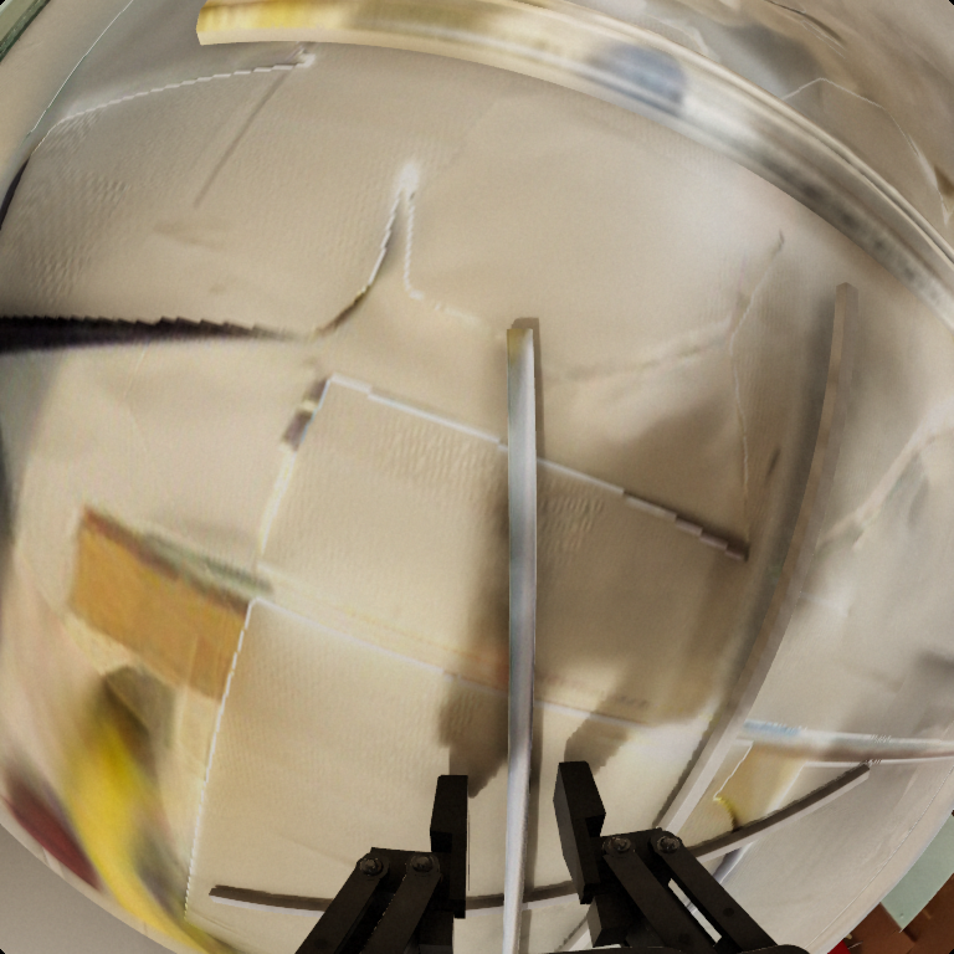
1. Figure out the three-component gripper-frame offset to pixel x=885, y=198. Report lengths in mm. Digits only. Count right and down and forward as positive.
[117, -165, 9]
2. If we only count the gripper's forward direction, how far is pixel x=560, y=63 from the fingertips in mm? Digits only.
14
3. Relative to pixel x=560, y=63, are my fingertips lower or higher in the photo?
Lower
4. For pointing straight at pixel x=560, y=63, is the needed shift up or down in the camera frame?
up
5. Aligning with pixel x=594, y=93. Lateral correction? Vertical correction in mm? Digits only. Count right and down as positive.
[22, -180]
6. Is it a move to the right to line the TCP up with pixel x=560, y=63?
Yes
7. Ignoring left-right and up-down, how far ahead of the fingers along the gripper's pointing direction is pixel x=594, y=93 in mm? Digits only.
18
